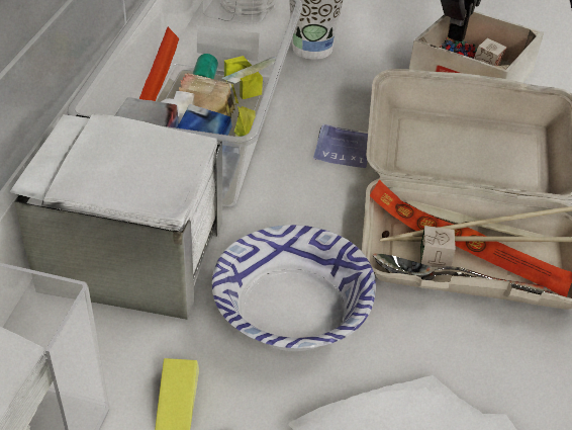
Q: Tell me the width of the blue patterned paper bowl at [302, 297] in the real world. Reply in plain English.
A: The span of the blue patterned paper bowl at [302, 297] from edge to edge is 5.9in.
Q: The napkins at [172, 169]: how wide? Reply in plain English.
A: The breadth of the napkins at [172, 169] is about 4.9in.
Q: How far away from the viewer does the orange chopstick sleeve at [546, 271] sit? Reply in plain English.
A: Measured from the camera, the orange chopstick sleeve at [546, 271] is 29.8in away.
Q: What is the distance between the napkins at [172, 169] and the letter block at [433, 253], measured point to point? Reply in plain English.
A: A straight line from the napkins at [172, 169] to the letter block at [433, 253] would be 10.9in long.
